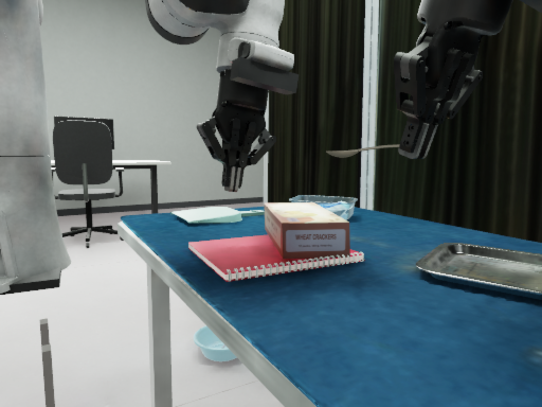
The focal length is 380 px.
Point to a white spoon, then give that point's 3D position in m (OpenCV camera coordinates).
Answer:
[355,152], at (0.102, -0.062, 0.463)

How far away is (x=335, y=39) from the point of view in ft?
3.96

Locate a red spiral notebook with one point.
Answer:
(238,250)

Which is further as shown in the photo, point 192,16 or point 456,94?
point 192,16

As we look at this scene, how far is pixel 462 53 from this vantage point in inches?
13.71

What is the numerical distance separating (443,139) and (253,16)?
613 millimetres

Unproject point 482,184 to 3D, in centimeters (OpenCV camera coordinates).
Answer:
(47.8, -4.2, 86.5)

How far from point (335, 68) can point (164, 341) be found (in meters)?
0.93

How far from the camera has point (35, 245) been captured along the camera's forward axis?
44.0cm

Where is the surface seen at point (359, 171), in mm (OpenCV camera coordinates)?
(270, -99, 1169)

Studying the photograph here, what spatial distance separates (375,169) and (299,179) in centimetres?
34.1

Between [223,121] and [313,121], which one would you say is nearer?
[223,121]

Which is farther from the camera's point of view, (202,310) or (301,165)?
(301,165)

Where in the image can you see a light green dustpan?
[230,217]

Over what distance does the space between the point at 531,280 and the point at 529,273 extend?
2.8 cm

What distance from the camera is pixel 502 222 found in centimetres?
83.5

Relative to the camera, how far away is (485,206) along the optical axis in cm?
86.4

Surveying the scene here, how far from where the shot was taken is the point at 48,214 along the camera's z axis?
0.46 m

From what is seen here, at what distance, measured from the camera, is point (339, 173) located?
1.23 meters

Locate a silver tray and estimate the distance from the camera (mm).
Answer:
[470, 272], 488 mm

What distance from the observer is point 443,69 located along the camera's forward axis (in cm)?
35.4
